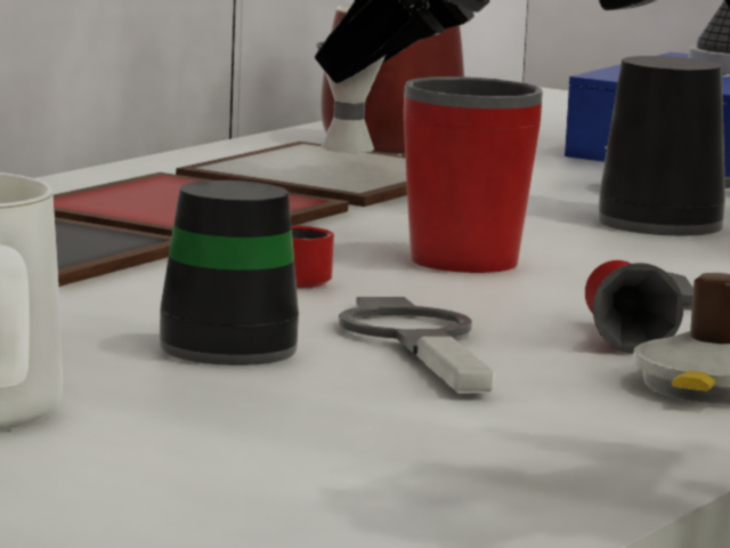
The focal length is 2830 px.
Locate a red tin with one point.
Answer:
[480,135]

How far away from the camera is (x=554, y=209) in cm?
163.9

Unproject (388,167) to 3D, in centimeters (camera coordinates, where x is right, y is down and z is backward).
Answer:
(1.4, -6.5, -171.5)

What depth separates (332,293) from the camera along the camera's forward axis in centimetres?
138.6

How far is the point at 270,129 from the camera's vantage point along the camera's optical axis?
187.3cm

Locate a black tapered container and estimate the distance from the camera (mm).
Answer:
(221,285), 1225 mm

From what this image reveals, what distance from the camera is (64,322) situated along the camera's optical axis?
1.299 m

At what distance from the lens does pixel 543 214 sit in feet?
5.326

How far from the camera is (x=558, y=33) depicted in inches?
84.93

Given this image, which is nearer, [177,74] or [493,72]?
[177,74]

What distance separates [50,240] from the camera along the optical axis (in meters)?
1.121

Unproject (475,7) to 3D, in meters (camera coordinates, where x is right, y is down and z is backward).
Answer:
(0.062, -0.150, -1.600)

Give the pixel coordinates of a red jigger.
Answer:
[655, 311]

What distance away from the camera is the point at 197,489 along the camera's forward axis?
1.045m

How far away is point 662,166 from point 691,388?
39.3 cm

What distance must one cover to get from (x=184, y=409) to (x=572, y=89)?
70.9 centimetres

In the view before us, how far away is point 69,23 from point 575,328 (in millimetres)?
462

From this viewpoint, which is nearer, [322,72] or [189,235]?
[189,235]

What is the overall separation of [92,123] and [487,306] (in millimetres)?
409

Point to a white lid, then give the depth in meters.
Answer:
(692, 373), 1.197 meters

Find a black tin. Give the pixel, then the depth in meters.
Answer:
(657, 135), 1.567 meters
